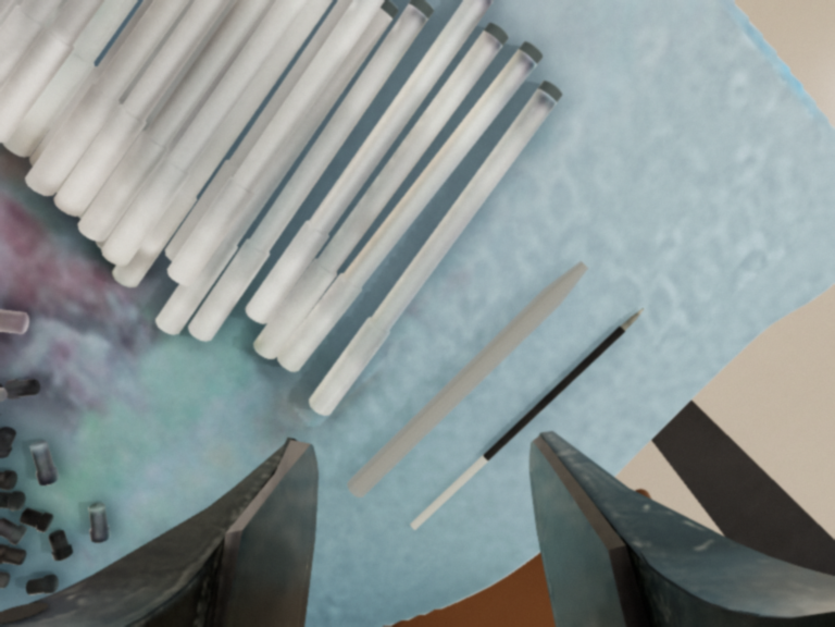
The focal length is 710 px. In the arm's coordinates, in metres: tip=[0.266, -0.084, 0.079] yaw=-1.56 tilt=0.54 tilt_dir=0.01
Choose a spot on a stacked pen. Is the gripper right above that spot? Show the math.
Stacked pen: at (48, 46)
Spot straight below the gripper: (415, 289)
Gap right in the image ≈ -0.116 m
Gap up in the image ≈ 0.088 m
Image right, in the arm's axes = (cos(yaw), sin(yaw)) = (cos(-1.56), sin(-1.56)) = (0.011, -1.000)
Image up, in the arm's axes = (-sin(yaw), cos(yaw)) = (1.000, 0.011)
Move = gap right × image right + gap up × image up = -0.116 × (0.011, -1.000) + 0.088 × (1.000, 0.011) = (0.087, 0.117) m
New position = tip + move = (0.266, -0.084) + (0.087, 0.117) = (0.353, 0.033) m
Distance to move = √(0.087² + 0.117²) = 0.146 m
Lined up (within 0.02 m)? 0.146 ≥ 0.02, so no
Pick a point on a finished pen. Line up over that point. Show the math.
Finished pen: at (346, 371)
Spot straight below the gripper: (415, 289)
Gap right in the image ≈ -0.027 m
Gap up in the image ≈ -0.031 m
Image right, in the arm's axes = (cos(yaw), sin(yaw)) = (cos(-1.56), sin(-1.56)) = (0.011, -1.000)
Image up, in the arm's axes = (-sin(yaw), cos(yaw)) = (1.000, 0.011)
Move = gap right × image right + gap up × image up = -0.027 × (0.011, -1.000) + (-0.031) × (1.000, 0.011) = (-0.031, 0.027) m
New position = tip + move = (0.266, -0.084) + (-0.031, 0.027) = (0.235, -0.057) m
Distance to move = √((-0.031)² + 0.027²) = 0.041 m
Lined up before the move (within 0.02 m)? 0.041 ≥ 0.02, so no
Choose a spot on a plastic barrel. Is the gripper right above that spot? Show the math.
Plastic barrel: at (486, 356)
Spot straight below the gripper: (415, 289)
Gap right in the image ≈ 0.027 m
Gap up in the image ≈ -0.028 m
Image right, in the arm's axes = (cos(yaw), sin(yaw)) = (cos(-1.56), sin(-1.56)) = (0.011, -1.000)
Image up, in the arm's axes = (-sin(yaw), cos(yaw)) = (1.000, 0.011)
Move = gap right × image right + gap up × image up = 0.027 × (0.011, -1.000) + (-0.028) × (1.000, 0.011) = (-0.028, -0.027) m
New position = tip + move = (0.266, -0.084) + (-0.028, -0.027) = (0.238, -0.111) m
Distance to move = √((-0.028)² + (-0.027)²) = 0.039 m
Lined up (within 0.02 m)? 0.039 ≥ 0.02, so no
